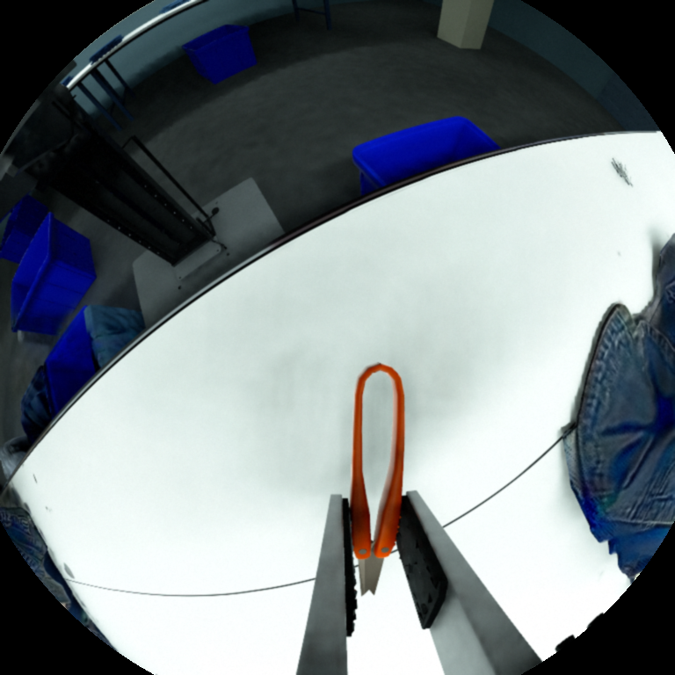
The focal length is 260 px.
<question>From the camera, how far is the blue crate at (57, 255)?
1: 31.6 inches
2: 16.7 inches</question>
<answer>1</answer>
<question>Distance of the orange handled thread snips at (388, 515) from the lens?
1: 2.9 inches
2: 4.5 inches</question>
<answer>1</answer>
<question>Give the depth of the point at (479, 424) relative to the camera.
1: 4.2 inches
2: 5.9 inches</question>
<answer>1</answer>
<question>What's the distance from my viewpoint to the point at (280, 288)?
1: 8.5 inches
2: 4.8 inches</question>
<answer>2</answer>
<question>distance camera the point at (204, 536)
1: 2.9 inches
2: 4.2 inches</question>
<answer>2</answer>
<question>Can you measure the blue crate at (57, 255) to the point at (546, 431)?
1: 51.6 inches
2: 36.6 inches
3: 72.6 inches
4: 26.0 inches</question>
<answer>3</answer>
<question>At what distance from the camera does the point at (282, 373) appear?
1: 4.6 inches
2: 2.8 inches</question>
<answer>1</answer>
